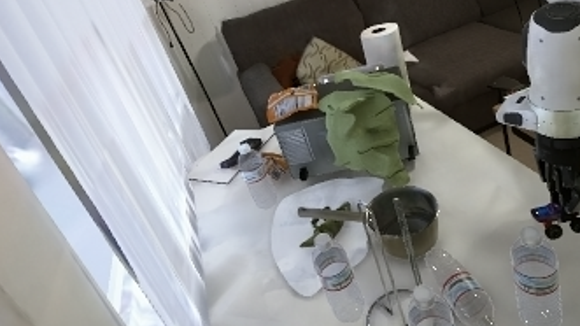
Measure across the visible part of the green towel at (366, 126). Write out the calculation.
True size ≈ 25.9 cm
Endpoints: (358, 171), (377, 72)
Apparent size = √((377 - 358)² + (171 - 72)²) = 101 px
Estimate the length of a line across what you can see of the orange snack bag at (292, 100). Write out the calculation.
True size ≈ 14.6 cm
Endpoints: (268, 109), (316, 93)
Apparent size = √((316 - 268)² + (109 - 93)²) = 51 px
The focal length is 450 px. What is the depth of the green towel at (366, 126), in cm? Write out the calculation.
Distance from the camera = focal length × true size / apparent size = 450 × 25.9 / 101 = 115.4 cm
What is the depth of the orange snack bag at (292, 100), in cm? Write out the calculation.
Distance from the camera = focal length × true size / apparent size = 450 × 14.6 / 51 = 128.8 cm
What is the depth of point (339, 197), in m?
1.13
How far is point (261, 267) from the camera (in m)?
1.03
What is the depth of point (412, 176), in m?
1.15
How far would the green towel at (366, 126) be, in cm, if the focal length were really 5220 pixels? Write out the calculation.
Distance from the camera = focal length × true size / apparent size = 5220 × 25.9 / 101 = 1338.6 cm
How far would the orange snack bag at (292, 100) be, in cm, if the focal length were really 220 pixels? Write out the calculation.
Distance from the camera = focal length × true size / apparent size = 220 × 14.6 / 51 = 63.0 cm
